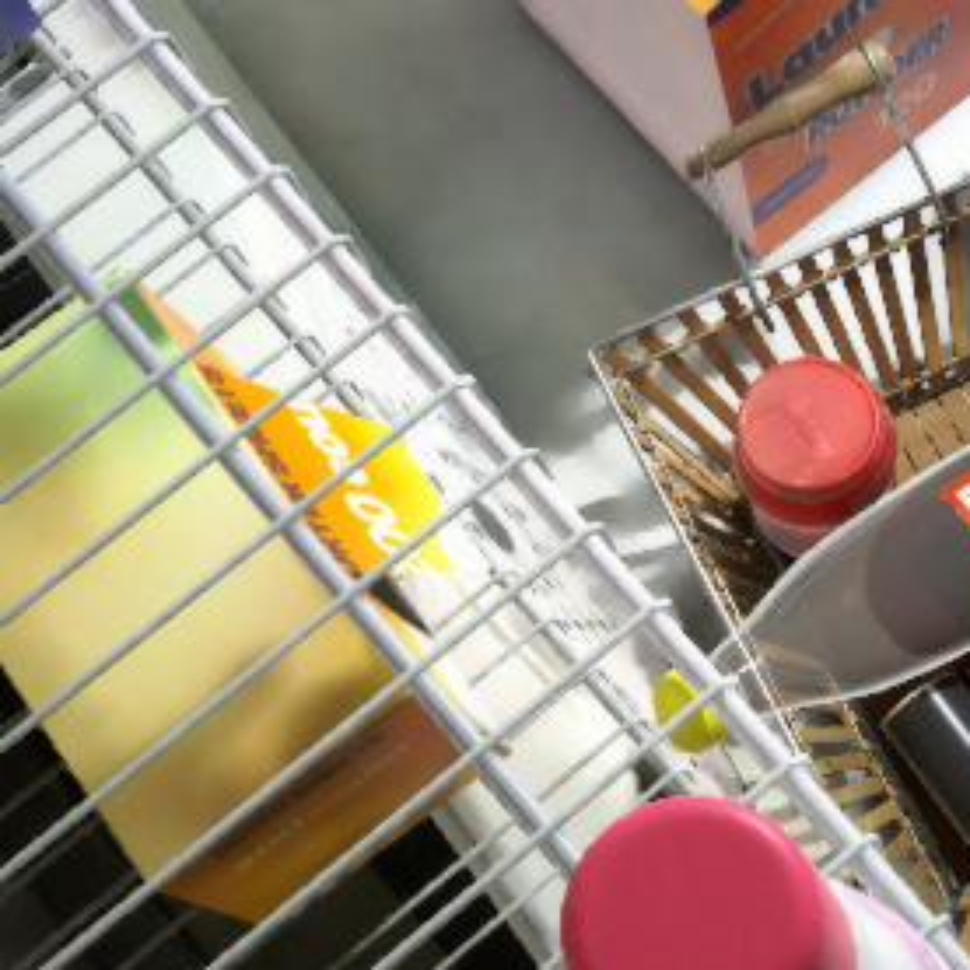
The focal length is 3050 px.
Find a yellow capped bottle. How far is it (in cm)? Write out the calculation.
Position in the image: (943, 527)
Edge pixels: (862, 511), (956, 661)
Size in the image = sqrt((956 - 862)**2 + (661 - 511)**2) = 177 px
Actual size ~ 7.7 cm
Distance = focal length * actual size / size in the image = 3050 * 7.7 / 177 = 132.7 cm
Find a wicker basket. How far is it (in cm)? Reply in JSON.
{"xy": [863, 75], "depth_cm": 133.9}
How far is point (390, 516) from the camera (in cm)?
105.4
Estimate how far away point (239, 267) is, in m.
1.170
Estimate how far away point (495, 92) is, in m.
1.526
